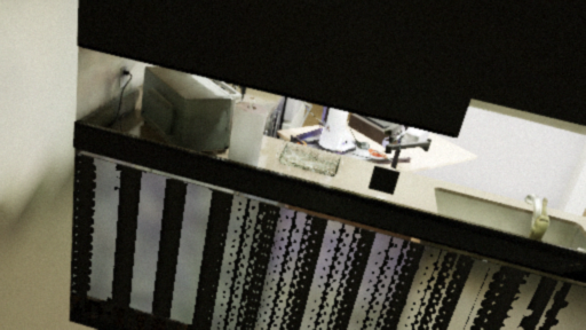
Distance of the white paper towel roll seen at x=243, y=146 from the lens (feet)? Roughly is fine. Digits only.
7

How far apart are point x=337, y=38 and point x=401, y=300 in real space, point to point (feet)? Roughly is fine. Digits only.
4

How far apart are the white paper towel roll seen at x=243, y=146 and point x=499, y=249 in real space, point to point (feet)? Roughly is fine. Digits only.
4

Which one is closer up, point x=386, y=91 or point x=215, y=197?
point x=386, y=91

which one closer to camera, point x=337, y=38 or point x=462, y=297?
point x=337, y=38

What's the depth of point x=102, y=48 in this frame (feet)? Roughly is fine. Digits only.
7

